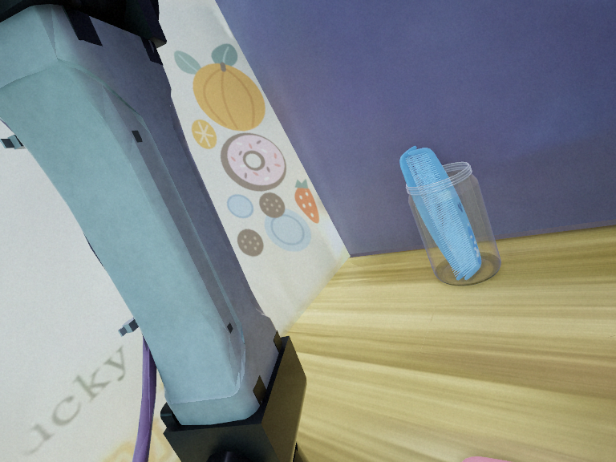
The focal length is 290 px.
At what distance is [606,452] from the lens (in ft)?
0.627

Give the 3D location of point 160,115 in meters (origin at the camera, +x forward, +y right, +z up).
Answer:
(0.137, -0.071, 0.055)

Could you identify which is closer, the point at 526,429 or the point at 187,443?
the point at 187,443

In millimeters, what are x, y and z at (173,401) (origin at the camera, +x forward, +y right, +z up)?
(156, -73, -93)

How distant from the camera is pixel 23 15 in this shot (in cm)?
9.8

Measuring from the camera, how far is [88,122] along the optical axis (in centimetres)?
11.3

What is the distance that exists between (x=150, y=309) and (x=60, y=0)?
12.8 centimetres

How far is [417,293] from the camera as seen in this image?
434 mm

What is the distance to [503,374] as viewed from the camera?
268 millimetres

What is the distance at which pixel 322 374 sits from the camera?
366 mm

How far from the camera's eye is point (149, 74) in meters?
0.137

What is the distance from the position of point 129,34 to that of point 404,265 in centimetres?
49.6

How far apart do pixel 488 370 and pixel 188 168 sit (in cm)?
31.7

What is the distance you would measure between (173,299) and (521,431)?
274 mm

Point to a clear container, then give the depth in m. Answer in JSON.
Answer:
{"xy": [443, 220], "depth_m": 0.370}

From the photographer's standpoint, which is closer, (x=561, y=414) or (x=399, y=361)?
(x=561, y=414)

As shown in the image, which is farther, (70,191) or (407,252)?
(407,252)

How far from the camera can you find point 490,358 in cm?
28.8

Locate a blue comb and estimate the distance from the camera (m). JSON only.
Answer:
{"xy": [407, 172], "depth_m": 0.407}
